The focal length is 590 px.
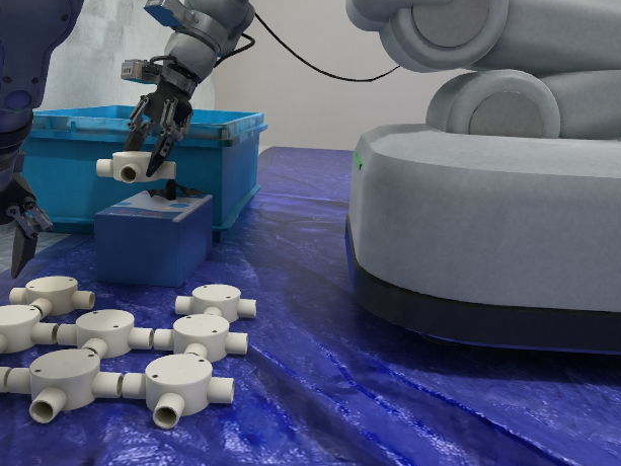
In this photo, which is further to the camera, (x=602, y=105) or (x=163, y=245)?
(x=163, y=245)

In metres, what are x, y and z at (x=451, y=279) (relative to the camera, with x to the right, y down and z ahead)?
(0.156, 0.051, 0.656)

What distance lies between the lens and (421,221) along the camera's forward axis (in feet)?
2.167

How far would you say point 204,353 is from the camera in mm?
668

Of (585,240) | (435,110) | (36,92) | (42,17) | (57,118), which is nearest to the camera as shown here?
(42,17)

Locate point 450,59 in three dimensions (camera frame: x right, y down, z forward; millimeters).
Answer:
(183, -228, 774)

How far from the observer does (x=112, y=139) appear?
1119 mm

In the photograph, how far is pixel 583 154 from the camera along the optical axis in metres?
0.663

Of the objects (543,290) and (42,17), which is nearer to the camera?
(42,17)

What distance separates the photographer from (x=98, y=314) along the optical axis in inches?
28.29

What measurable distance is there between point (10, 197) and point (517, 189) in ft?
1.597

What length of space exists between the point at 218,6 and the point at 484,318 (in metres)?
0.582

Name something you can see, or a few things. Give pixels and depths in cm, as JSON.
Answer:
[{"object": "white fitting", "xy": [117, 168], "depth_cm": 83.6}]

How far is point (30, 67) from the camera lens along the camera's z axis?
368 mm

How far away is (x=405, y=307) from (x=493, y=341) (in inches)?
4.07

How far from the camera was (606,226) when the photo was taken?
2.056 ft

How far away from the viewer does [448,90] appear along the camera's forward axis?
0.878 metres

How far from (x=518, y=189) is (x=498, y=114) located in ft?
0.648
